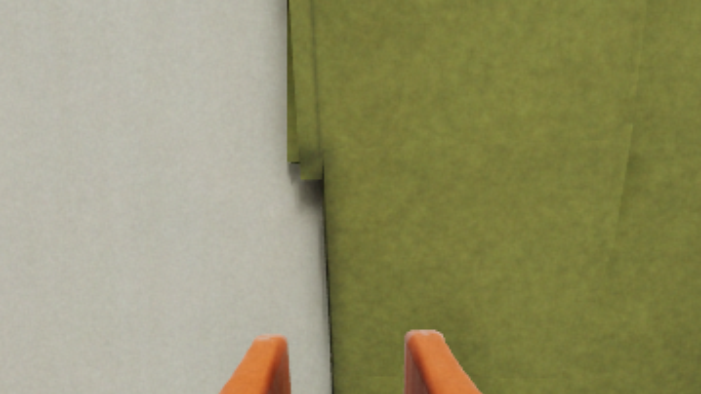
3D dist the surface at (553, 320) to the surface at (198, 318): 110 mm
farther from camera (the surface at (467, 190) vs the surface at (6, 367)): the surface at (6, 367)
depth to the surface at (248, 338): 166 mm
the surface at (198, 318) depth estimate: 166 mm
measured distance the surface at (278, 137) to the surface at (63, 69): 64 mm
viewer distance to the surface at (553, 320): 150 mm
